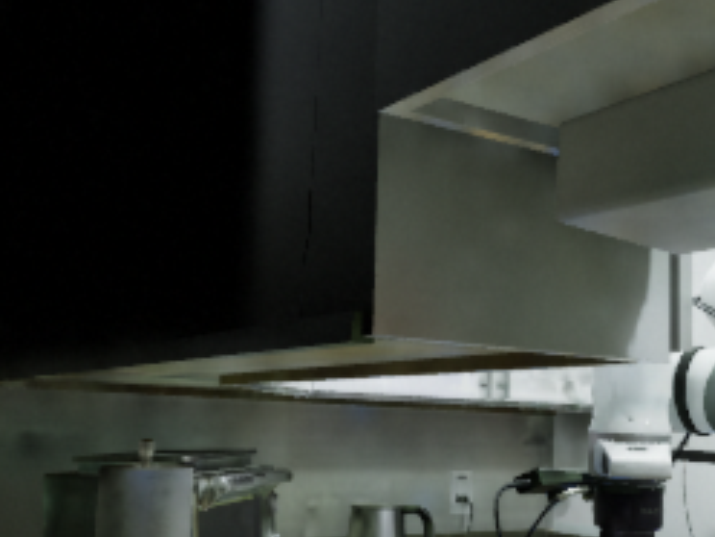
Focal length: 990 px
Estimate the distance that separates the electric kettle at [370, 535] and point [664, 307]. Roughly 1367 millimeters.
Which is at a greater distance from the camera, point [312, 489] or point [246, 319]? Point [312, 489].
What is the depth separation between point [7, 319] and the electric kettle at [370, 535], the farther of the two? Roughly 422 millimeters.
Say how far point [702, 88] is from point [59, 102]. Roughly 1076 millimeters.
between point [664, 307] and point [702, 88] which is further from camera Point [664, 307].
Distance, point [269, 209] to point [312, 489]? Roughly 1592 millimeters.
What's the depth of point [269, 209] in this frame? Roughly 845 millimeters.
